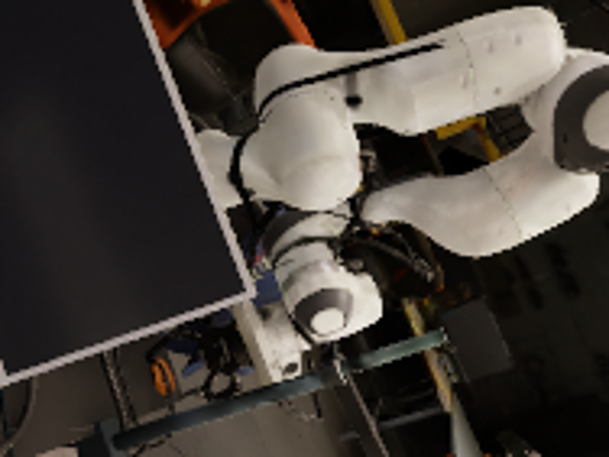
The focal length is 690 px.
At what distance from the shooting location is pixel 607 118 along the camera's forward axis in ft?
2.85

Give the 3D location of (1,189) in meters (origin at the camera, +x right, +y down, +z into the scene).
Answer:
(-0.267, -0.037, 0.569)

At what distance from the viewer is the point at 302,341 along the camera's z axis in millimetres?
1076

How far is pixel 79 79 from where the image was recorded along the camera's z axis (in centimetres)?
62.1

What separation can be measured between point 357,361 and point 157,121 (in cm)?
36.6

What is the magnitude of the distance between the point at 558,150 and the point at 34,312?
646mm

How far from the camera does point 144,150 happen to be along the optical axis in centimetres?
62.4

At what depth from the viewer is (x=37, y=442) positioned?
0.74m

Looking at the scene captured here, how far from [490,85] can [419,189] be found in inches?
6.66

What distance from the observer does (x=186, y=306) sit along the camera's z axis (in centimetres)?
60.0

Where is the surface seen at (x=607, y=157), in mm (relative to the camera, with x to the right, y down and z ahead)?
(319, -73, 898)

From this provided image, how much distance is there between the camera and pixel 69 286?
568 mm

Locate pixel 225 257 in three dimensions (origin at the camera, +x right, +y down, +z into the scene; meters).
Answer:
(-0.075, 0.027, 0.624)

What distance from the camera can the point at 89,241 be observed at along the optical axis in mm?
585

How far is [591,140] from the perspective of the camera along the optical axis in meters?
0.89

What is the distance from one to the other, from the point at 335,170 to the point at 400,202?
0.20m
